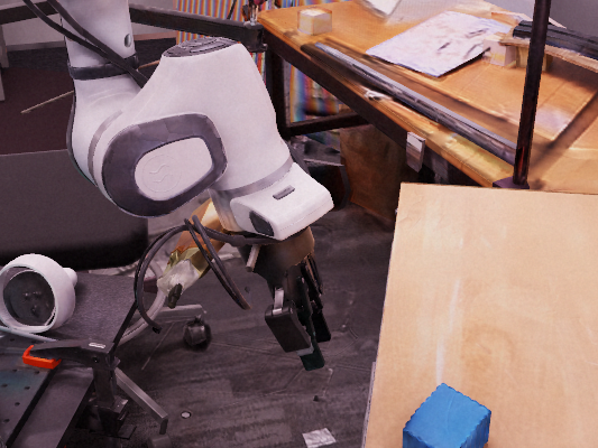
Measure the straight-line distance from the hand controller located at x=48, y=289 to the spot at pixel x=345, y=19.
1.33 m
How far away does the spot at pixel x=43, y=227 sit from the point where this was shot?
1.74 m
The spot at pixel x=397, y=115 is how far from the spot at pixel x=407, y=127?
0.04 m
